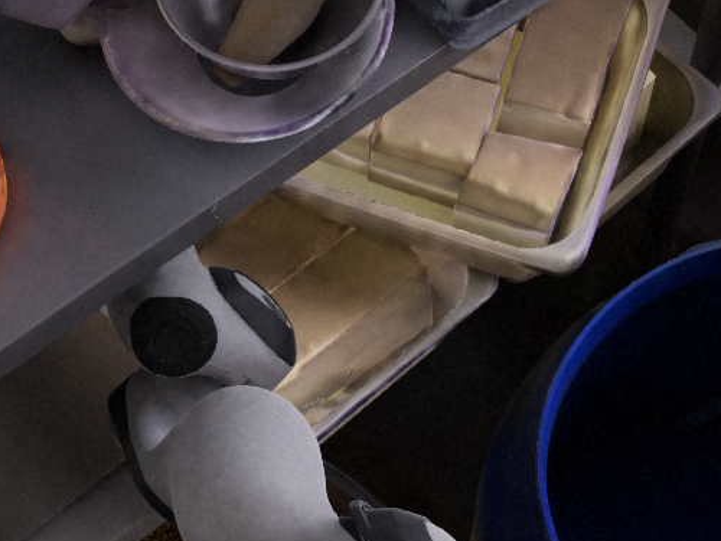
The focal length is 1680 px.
(1) How far away from the viewer does the surface at (195, 472) sit? A rough figure will do.
Solution: The surface at (195, 472) sits about 1.1 m away.
(2) Which object, the surface at (114, 489) or the surface at (602, 533), has more distance to the camera?
Solution: The surface at (602, 533) is the farther one.
(3) How much further away from here is the surface at (511, 244) than the surface at (480, 18)? A rough figure will do.
Solution: The surface at (511, 244) is farther by 0.3 m.
(4) Which one is closer to the lens, the surface at (685, 88) or the surface at (450, 344), in this image?
Solution: It's the surface at (685, 88).
